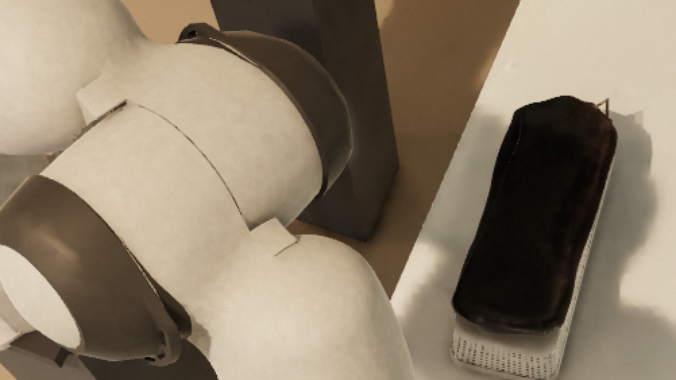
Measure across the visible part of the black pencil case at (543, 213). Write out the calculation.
Real size ≈ 9.5 cm
Edge pixels: (488, 196), (591, 228)
Apparent size = √((591 − 488)² + (228 − 196)²) = 108 px
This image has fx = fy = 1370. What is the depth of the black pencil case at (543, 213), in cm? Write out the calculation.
Distance from the camera = focal length × real size / apparent size = 1370 × 9.5 / 108 = 120.5 cm
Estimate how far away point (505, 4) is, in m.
2.25
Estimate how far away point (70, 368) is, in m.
1.30
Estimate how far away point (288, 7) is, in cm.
155.6
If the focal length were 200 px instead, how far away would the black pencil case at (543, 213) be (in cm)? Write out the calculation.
Distance from the camera = focal length × real size / apparent size = 200 × 9.5 / 108 = 17.6 cm
